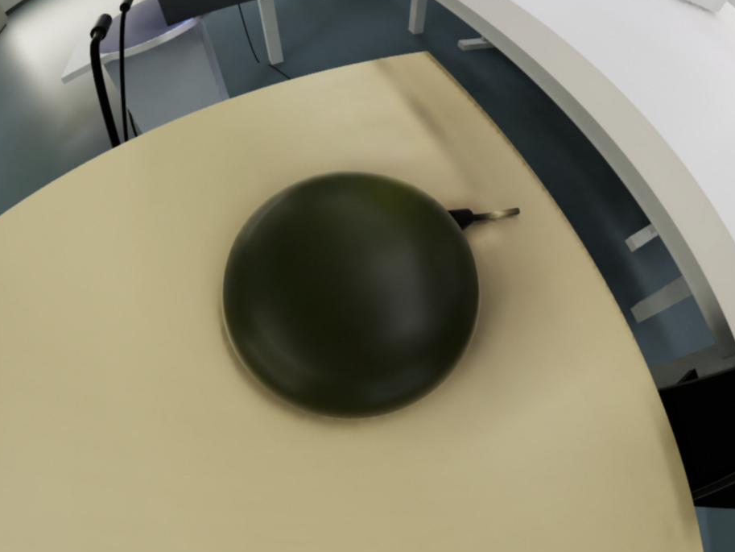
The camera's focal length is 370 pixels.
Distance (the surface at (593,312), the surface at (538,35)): 0.138 m
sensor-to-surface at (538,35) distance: 0.144 m
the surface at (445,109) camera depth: 0.186 m
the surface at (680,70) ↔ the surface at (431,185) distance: 0.186 m
